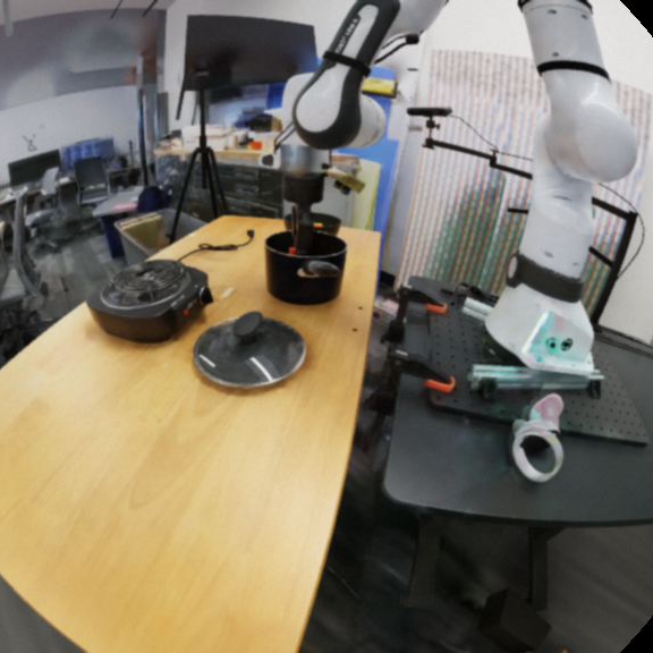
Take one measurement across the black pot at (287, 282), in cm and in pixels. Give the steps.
Real span ~ 15.2 cm
Opposite edges: (265, 266), (344, 269)
Span in pixels = sqrt((344 - 265)**2 + (269 - 266)**2) = 79 px
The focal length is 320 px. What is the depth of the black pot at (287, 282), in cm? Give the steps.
Distance from the camera = focal length * real span / span in pixels = 320 * 15.2 / 79 = 61.6 cm
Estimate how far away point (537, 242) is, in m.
0.344
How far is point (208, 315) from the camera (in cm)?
57.0
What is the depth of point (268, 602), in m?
0.200
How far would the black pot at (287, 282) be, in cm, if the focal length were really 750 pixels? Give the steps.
Distance from the camera = focal length * real span / span in pixels = 750 * 15.2 / 79 = 144.3 cm
